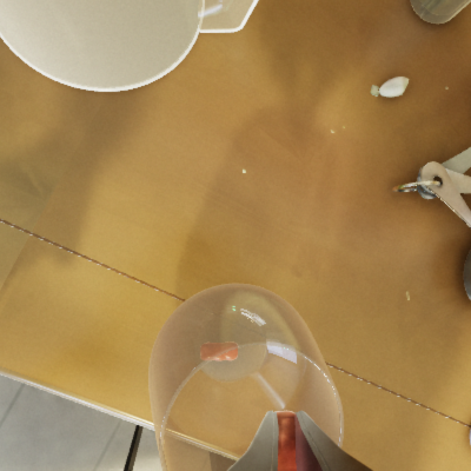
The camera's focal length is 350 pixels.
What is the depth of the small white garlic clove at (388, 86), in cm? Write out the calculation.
True span ≈ 2.5 cm
Opposite edges: (372, 86), (405, 86)
Span in the image = 405 - 372 = 33 px
Distance from the camera = focal length × true span / span in the image = 350 × 2.5 / 33 = 26.5 cm
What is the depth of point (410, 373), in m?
0.261
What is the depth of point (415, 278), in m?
0.262
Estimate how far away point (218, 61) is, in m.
0.234
